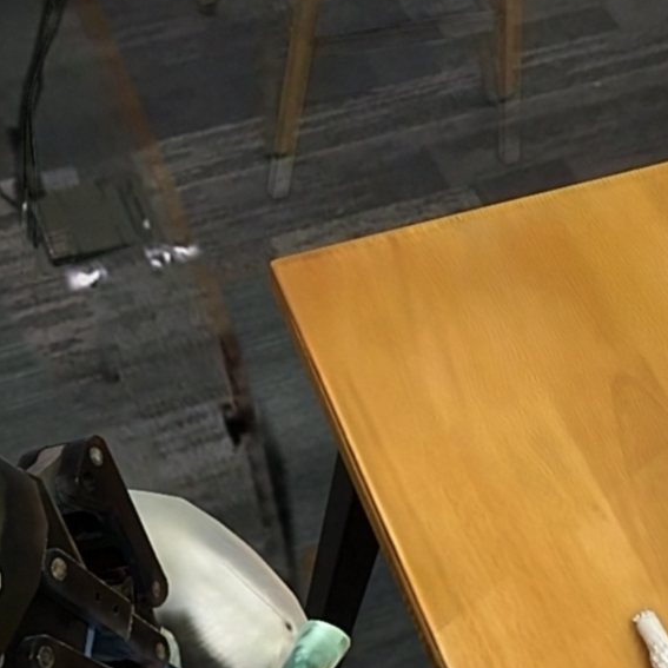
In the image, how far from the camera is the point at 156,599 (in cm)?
33.8

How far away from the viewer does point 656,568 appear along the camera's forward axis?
2.324 ft

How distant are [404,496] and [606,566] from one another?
0.13 m

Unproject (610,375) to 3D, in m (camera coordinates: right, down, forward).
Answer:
(0.188, 0.030, 0.791)

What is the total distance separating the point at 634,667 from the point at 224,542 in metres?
0.34

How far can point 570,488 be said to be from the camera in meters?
0.74

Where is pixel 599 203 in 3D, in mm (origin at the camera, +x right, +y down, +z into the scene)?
(197, -95, 882)

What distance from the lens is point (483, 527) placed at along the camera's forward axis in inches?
28.07

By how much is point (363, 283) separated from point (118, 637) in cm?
52.5

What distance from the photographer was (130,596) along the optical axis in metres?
0.34

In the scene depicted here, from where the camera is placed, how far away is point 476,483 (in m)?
0.73

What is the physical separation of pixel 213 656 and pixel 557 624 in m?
0.35

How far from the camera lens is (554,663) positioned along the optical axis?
66.4cm

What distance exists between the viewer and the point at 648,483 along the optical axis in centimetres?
74.4

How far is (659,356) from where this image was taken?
0.80m

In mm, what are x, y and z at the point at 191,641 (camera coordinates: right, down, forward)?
(-50, 107, 380)
